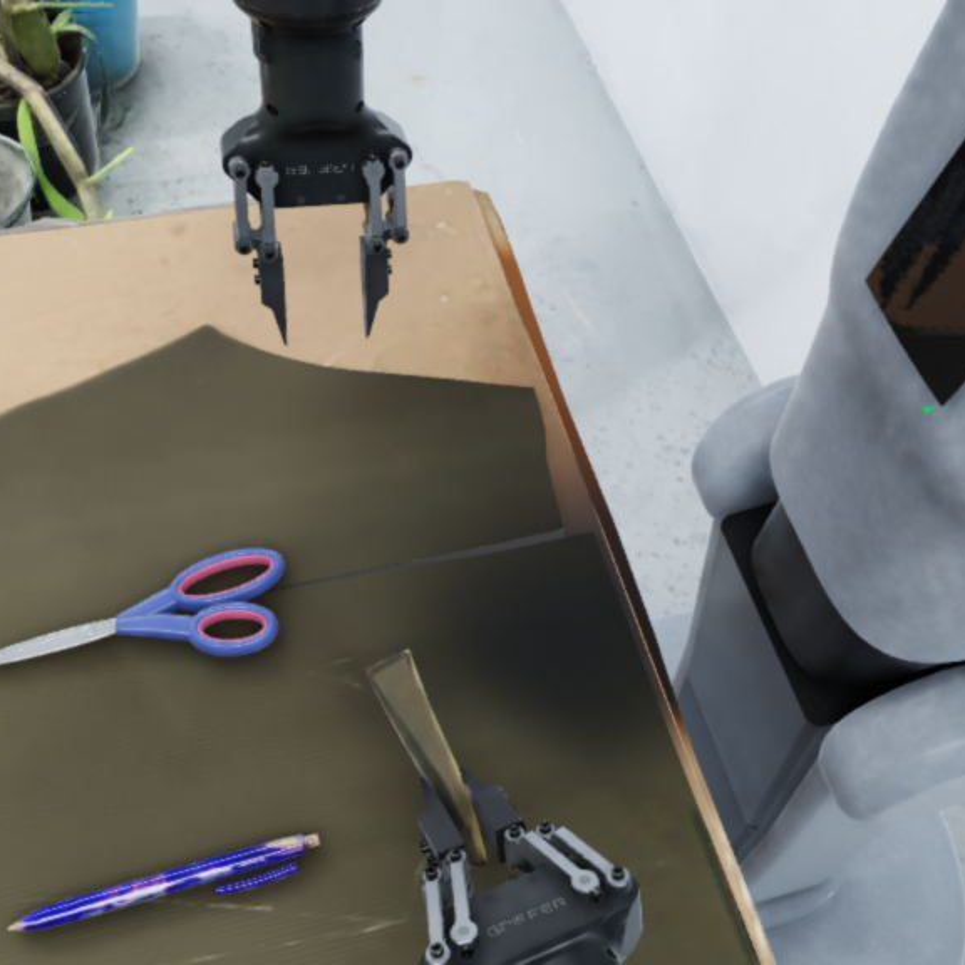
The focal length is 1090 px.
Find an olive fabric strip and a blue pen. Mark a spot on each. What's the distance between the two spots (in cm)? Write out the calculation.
Olive fabric strip: pixel (446, 774), depth ≈ 51.0 cm
Blue pen: pixel (116, 898), depth ≈ 54.2 cm
Offset across the image ≈ 18.0 cm
Depth offset = 54.2 - 51.0 = 3.2 cm
Total distance = √(offset across the image² + depth offset²) = √(18.0² + 3.2²) = 18.3 cm
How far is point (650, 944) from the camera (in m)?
0.568
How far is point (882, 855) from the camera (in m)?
1.256
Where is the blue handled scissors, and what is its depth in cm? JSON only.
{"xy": [213, 605], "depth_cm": 63.3}
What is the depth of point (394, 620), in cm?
65.2
